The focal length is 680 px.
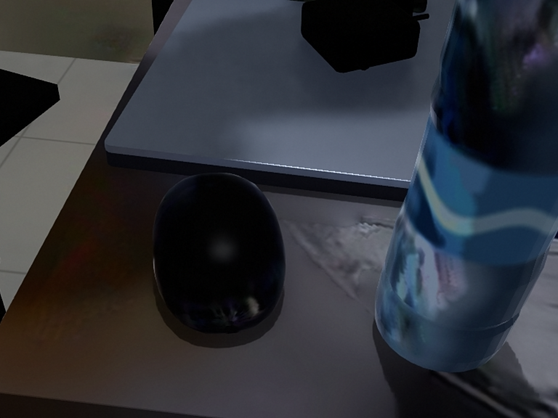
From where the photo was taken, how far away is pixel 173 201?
33.1 cm

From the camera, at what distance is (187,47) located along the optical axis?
0.482 m

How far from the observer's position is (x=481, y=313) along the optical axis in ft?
0.863

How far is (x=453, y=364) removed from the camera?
28.7 centimetres

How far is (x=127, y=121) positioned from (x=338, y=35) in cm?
14.9

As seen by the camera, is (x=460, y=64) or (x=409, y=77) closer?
(x=460, y=64)

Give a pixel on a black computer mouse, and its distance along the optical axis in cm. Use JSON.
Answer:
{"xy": [240, 279], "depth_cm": 29.8}

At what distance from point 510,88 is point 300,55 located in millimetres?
297

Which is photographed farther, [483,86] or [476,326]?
[476,326]

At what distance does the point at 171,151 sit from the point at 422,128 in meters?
0.153

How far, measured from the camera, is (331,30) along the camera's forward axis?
1.497ft

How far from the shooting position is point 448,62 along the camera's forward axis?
217 millimetres

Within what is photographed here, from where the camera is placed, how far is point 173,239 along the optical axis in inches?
12.26

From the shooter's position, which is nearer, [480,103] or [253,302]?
[480,103]

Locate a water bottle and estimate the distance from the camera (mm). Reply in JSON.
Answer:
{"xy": [553, 73], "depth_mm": 192}

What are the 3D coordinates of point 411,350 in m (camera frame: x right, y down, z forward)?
(0.056, 0.060, 0.289)

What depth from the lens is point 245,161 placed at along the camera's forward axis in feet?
1.258

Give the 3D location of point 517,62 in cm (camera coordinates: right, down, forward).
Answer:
(6.8, -4.2, 19.4)

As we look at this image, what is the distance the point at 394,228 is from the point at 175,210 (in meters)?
0.106
